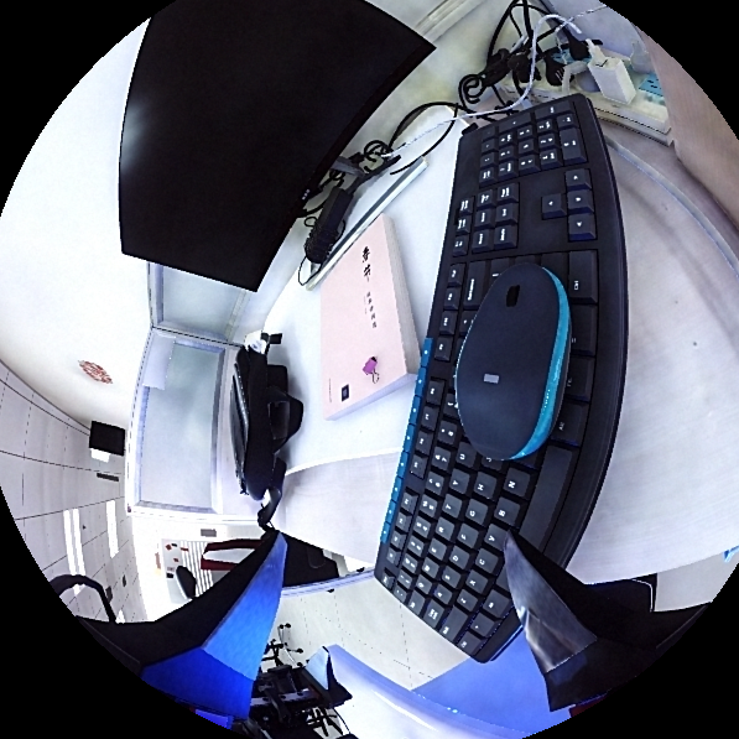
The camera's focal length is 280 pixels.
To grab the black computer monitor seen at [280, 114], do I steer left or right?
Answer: left
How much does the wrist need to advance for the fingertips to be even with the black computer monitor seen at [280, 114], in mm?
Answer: 243
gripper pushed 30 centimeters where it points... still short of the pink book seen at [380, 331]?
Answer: No.
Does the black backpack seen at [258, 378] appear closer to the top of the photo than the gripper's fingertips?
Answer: Yes.
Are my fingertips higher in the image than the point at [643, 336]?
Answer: No.
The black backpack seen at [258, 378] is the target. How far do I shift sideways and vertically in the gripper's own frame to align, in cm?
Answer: left by 23.3, then down by 7.4
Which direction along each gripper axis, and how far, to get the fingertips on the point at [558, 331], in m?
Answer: right by 0.074, then up by 0.073, then forward by 0.045
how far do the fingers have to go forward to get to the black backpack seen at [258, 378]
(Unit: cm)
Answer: 37.2
